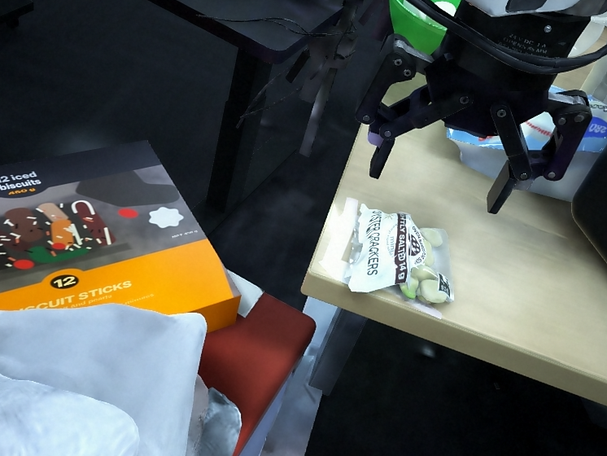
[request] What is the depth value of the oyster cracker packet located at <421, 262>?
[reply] 21.4 inches
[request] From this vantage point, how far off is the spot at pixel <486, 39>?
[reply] 15.0 inches
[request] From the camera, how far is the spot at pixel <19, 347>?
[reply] 14.7 inches
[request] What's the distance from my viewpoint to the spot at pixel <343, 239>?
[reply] 22.4 inches
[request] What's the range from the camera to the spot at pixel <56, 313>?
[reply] 16.6 inches
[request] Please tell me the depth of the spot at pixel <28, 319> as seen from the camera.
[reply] 15.8 inches
